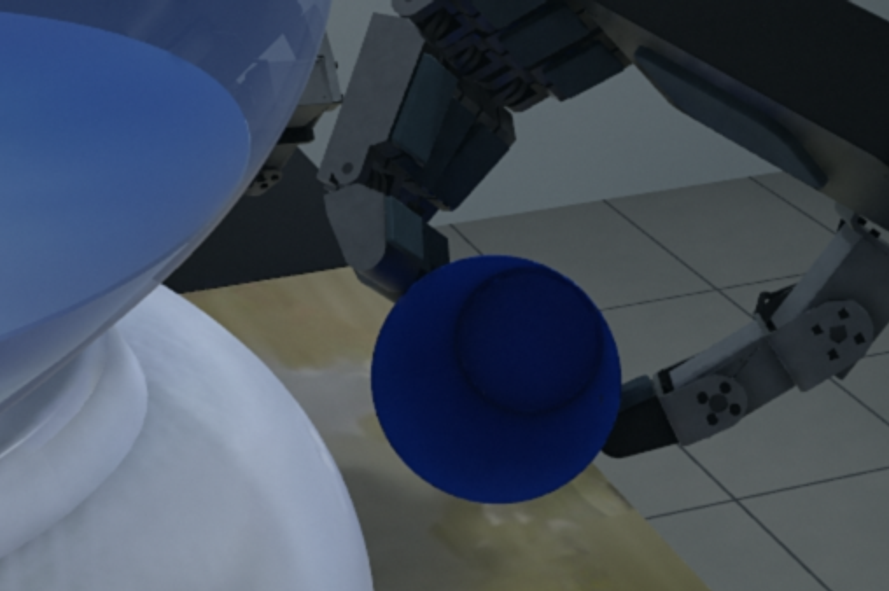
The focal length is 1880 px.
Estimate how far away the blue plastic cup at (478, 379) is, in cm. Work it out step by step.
Physical size ≈ 8.5 cm
Edges: (371, 379), (620, 379)
Apparent size = 620 − 371 = 249 px
Distance from the camera = focal length × physical size / apparent size = 1880 × 8.5 / 249 = 64.2 cm
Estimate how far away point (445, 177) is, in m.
0.654
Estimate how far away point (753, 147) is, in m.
0.591
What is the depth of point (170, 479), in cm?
36.4
